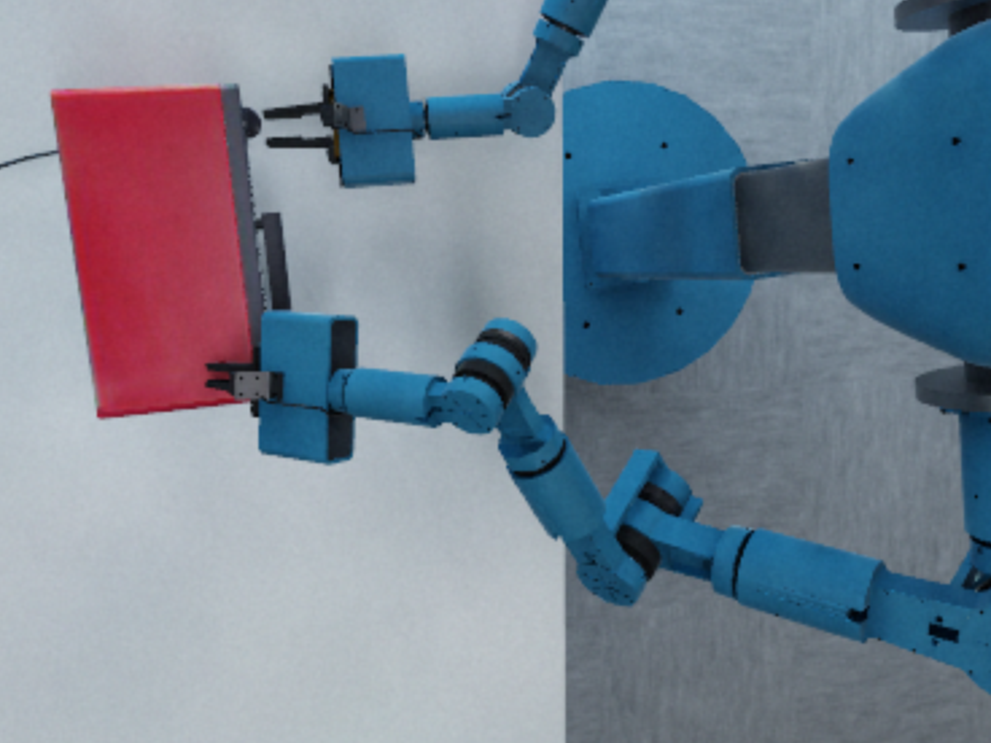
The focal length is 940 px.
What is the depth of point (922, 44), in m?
2.150
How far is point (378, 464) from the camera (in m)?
1.250
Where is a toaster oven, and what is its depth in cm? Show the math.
Location: (130, 240)
Edge pixels: (155, 86), (201, 408)
Size in the image = sqrt((201 - 155)^2 + (408 - 86)^2) = 325 px
Physical size: about 33.0 cm
Depth = focal length * physical size / size in the image = 940 * 33.0 / 325 = 95.4 cm
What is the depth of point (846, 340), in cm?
219.9
